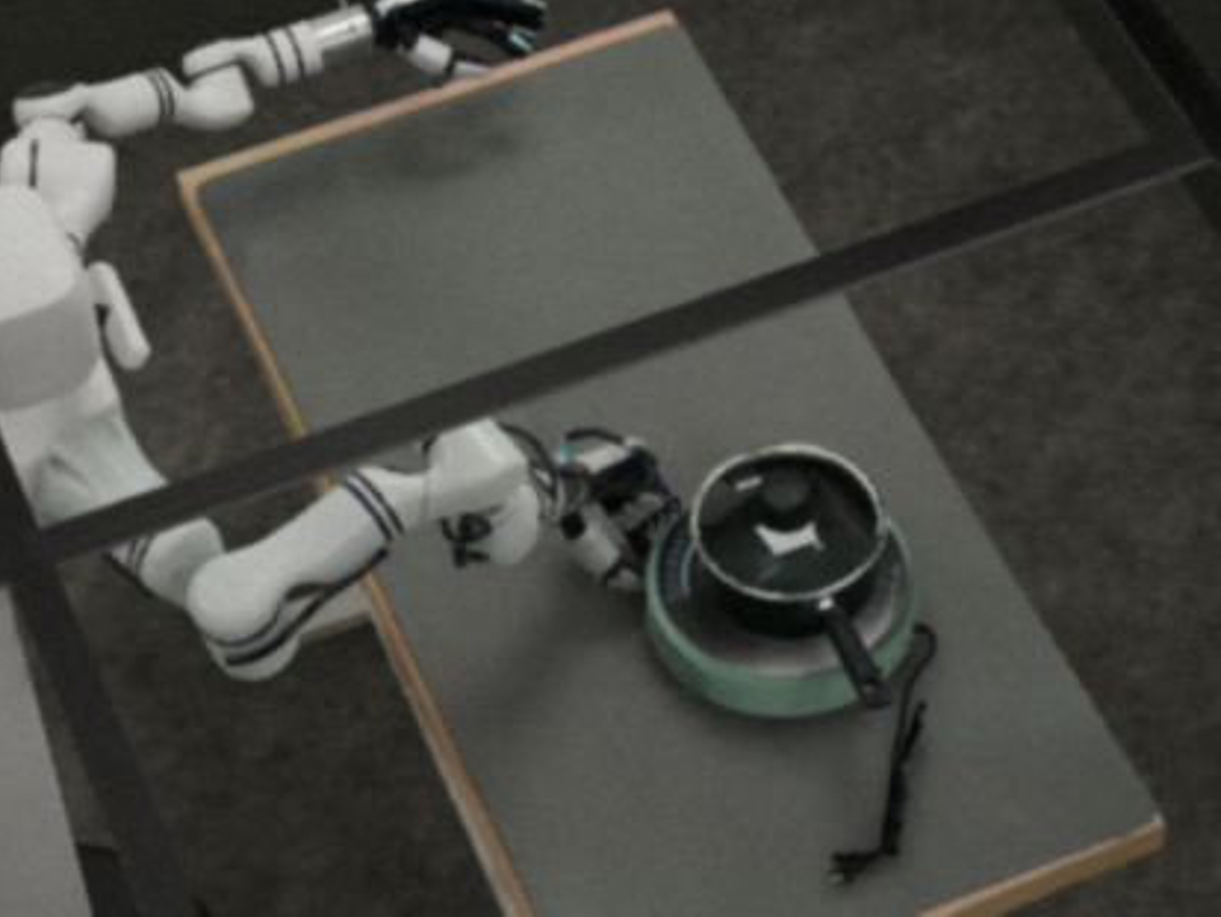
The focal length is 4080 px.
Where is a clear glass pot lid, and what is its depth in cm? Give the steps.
Position in the image: (809, 499)
Edge pixels: (690, 521), (884, 521)
Span in the image = 884 − 690 = 194 px
True span ≈ 19.2 cm
Distance = focal length × true span / span in the image = 4080 × 19.2 / 194 = 403.8 cm
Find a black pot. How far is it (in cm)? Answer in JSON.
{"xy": [815, 617], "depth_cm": 402.7}
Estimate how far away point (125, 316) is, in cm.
372.2
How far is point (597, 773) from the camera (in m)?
4.06
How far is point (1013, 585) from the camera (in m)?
4.17
